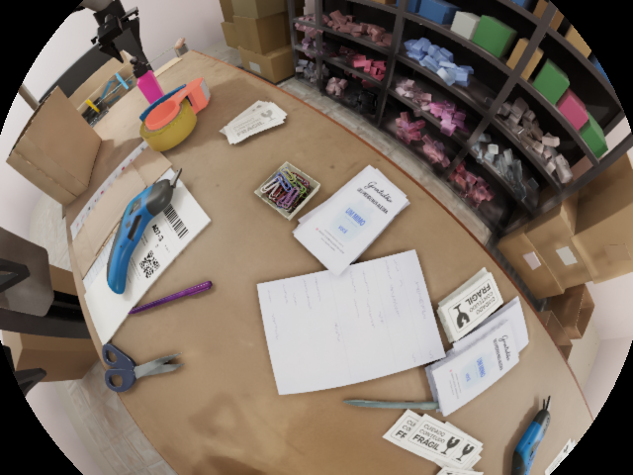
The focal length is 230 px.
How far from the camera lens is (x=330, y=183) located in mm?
321

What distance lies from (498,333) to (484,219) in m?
1.408

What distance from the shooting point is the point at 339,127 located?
0.360 meters

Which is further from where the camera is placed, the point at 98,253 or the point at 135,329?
the point at 98,253

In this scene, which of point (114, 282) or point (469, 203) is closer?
point (114, 282)

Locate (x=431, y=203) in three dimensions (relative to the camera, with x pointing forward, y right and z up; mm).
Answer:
(309, 171, 51)

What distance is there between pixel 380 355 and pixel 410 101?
4.646ft

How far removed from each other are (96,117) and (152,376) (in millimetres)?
860

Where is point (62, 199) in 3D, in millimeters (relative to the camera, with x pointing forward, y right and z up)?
(313, -638, 96)

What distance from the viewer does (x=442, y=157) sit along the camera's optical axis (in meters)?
1.292

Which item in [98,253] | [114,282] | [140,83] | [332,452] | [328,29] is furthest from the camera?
[328,29]

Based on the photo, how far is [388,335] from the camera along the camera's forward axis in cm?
24.7

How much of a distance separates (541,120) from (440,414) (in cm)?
152.8

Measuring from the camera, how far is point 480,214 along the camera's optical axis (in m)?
1.290

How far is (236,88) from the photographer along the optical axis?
16.29 inches

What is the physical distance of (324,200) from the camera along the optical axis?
31.2 cm

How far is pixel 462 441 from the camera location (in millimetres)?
180
